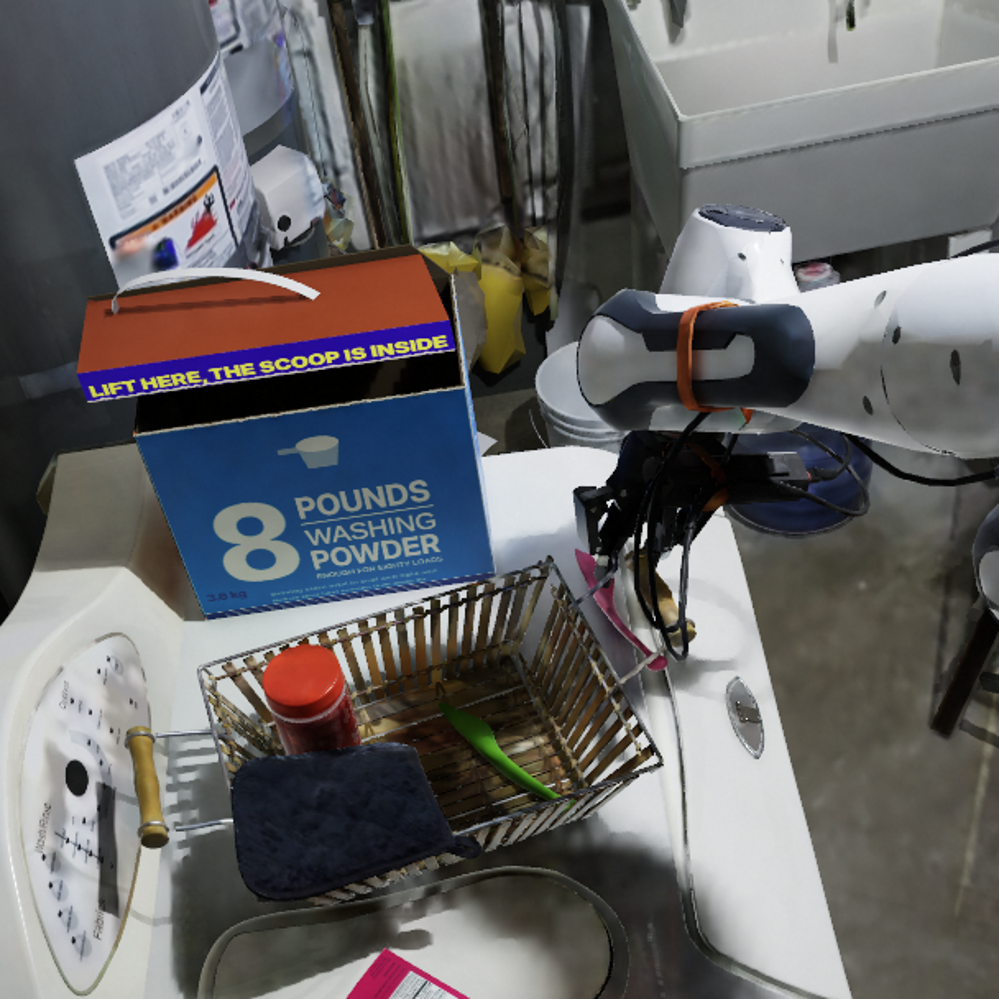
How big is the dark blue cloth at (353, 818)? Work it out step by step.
True size ≈ 15.6 cm
Edge pixels: (235, 835), (438, 806)
Size in pixels = sqrt((438 - 235)^2 + (835 - 806)^2) = 205 px
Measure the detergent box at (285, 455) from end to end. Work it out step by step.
True size ≈ 32.6 cm
Edge pixels: (258, 268), (307, 606)
Size in pixels = sqrt((307 - 258)^2 + (606 - 268)^2) = 342 px
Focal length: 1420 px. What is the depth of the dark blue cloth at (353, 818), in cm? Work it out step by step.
Distance from the camera = focal length * true size / size in pixels = 1420 * 15.6 / 205 = 108.1 cm
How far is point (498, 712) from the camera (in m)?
1.262
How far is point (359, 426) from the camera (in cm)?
122.3
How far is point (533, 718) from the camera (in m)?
1.248
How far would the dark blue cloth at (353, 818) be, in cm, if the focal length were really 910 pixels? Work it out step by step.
Distance from the camera = focal length * true size / size in pixels = 910 * 15.6 / 205 = 69.2 cm
